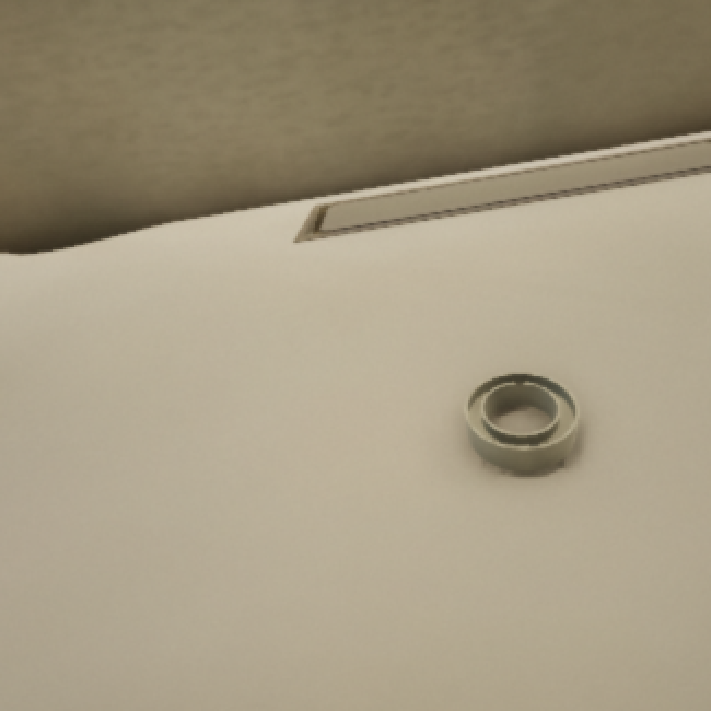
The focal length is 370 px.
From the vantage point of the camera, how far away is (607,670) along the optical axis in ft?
0.21

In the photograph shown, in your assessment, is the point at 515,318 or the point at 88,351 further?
the point at 88,351

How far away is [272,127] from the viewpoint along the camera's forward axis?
0.54 meters

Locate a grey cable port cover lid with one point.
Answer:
(432, 200)

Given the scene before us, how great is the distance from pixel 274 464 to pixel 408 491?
5.5 centimetres

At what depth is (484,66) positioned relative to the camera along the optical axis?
1.513 feet

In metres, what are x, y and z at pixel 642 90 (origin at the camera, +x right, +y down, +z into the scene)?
(0.378, -0.340, 0.441)

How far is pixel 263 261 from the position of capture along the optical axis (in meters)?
0.36

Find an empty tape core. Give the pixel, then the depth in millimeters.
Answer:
(563,410), 118 millimeters

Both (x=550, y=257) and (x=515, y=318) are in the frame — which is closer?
(x=515, y=318)

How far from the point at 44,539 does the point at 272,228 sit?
1.190 ft

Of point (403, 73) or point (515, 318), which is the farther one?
point (403, 73)

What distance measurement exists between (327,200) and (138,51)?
24.4 centimetres

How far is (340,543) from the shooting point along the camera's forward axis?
4.40 inches

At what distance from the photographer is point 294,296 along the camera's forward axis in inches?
11.03

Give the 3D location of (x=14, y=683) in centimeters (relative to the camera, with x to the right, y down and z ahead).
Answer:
(-8.3, 8.6, 11.0)

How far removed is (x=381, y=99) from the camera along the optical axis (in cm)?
49.8

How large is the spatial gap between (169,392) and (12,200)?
58.3cm

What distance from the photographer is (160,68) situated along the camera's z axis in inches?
20.53
